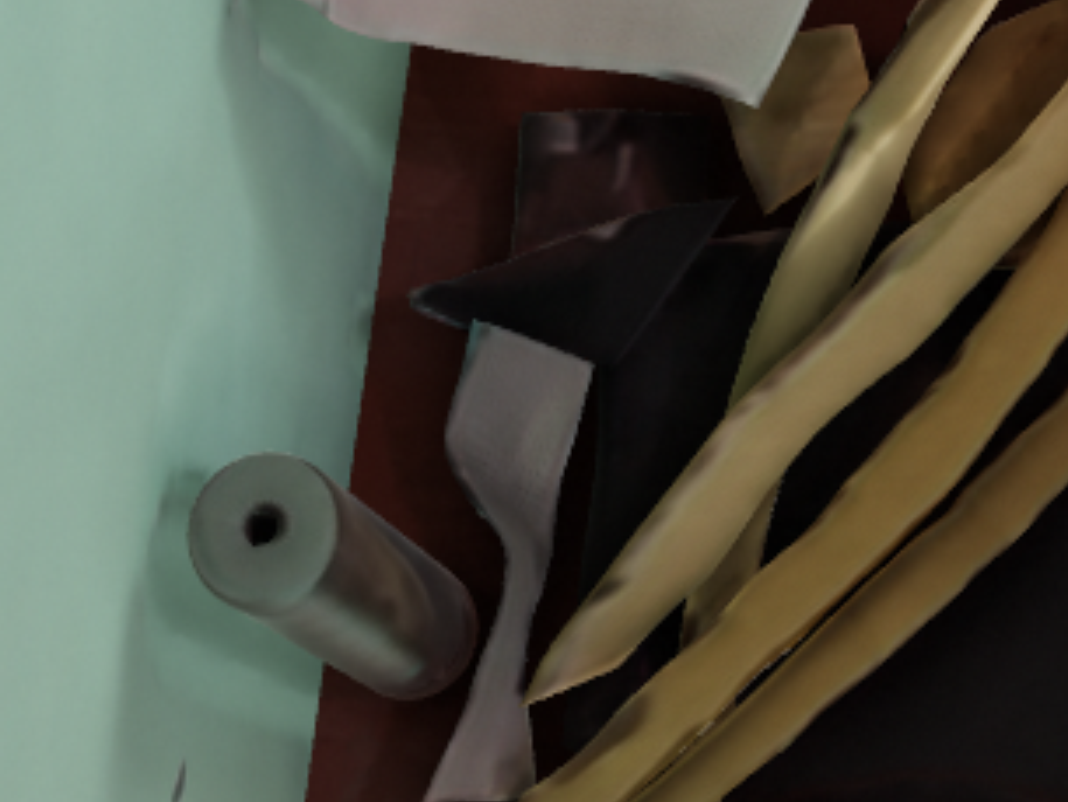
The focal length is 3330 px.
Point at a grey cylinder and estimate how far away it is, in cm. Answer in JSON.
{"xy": [323, 600], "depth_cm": 81.3}
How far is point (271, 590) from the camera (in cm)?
80.0
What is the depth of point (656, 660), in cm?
90.8
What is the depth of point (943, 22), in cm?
87.1
